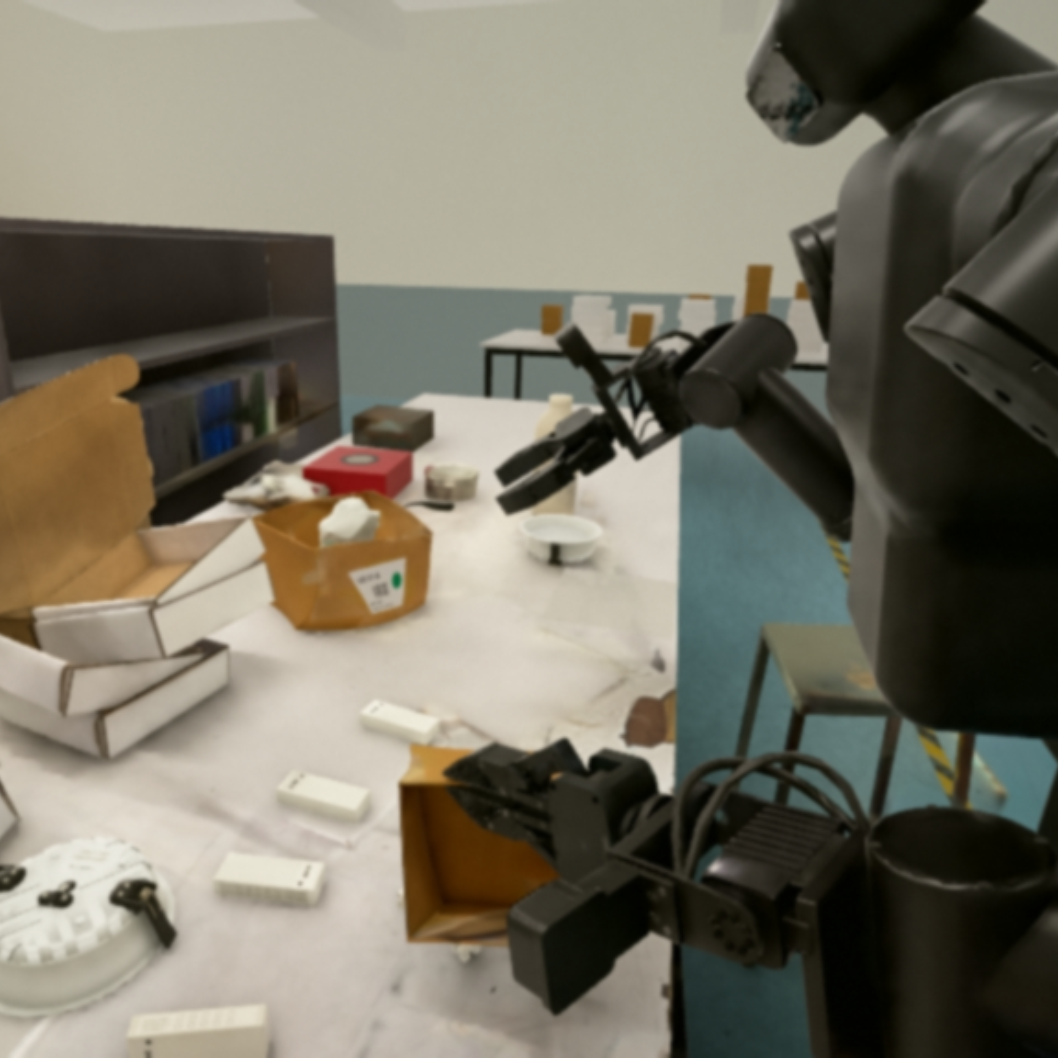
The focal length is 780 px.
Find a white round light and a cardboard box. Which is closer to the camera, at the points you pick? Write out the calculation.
White round light: at (96, 911), depth ≈ 64.1 cm
Cardboard box: at (56, 436), depth ≈ 91.9 cm
Comparison: 64.1 < 91.9
Closer: white round light
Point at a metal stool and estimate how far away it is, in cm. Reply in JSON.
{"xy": [825, 654], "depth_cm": 145.3}
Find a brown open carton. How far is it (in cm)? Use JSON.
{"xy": [326, 581], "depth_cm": 116.4}
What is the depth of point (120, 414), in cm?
101.7
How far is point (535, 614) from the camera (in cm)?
129.3
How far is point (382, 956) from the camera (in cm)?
66.4
